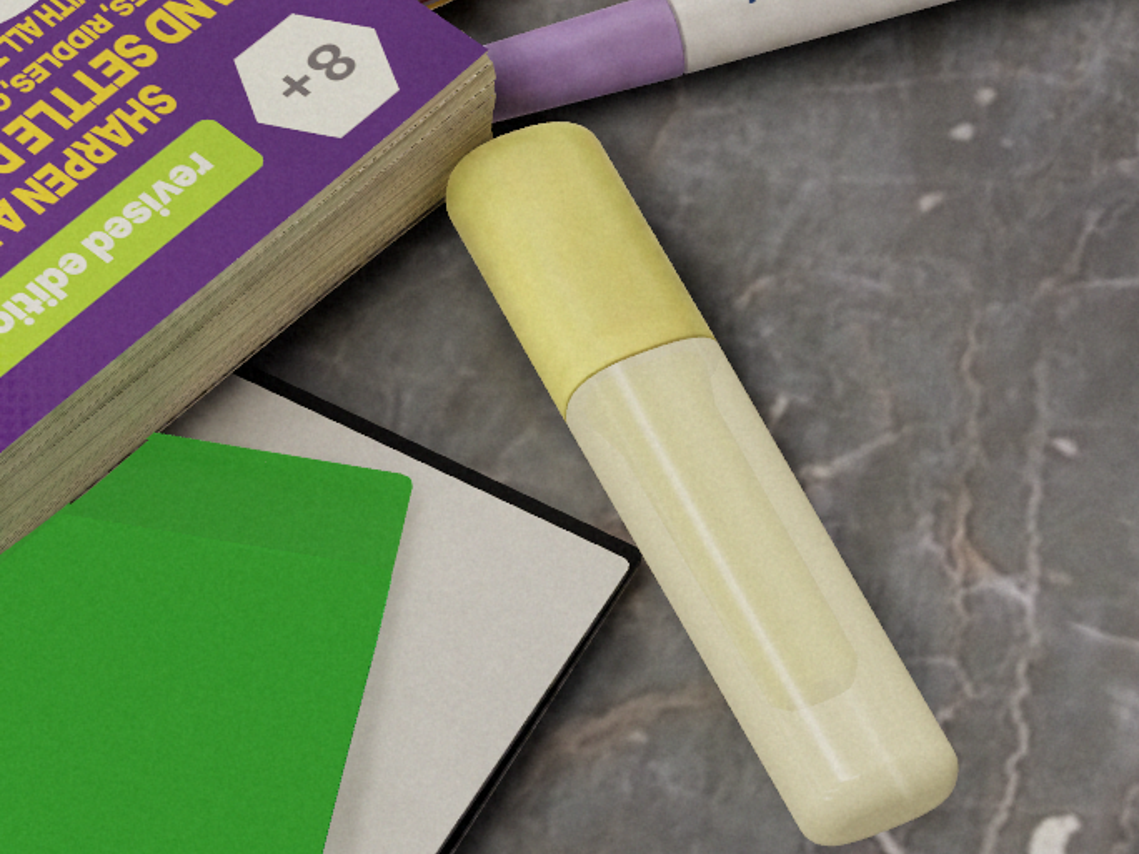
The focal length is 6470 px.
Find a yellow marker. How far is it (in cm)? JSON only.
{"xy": [710, 470], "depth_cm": 88.0}
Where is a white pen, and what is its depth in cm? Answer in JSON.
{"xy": [781, 5], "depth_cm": 93.0}
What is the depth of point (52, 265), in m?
0.88
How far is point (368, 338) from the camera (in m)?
0.91
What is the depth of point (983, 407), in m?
0.91
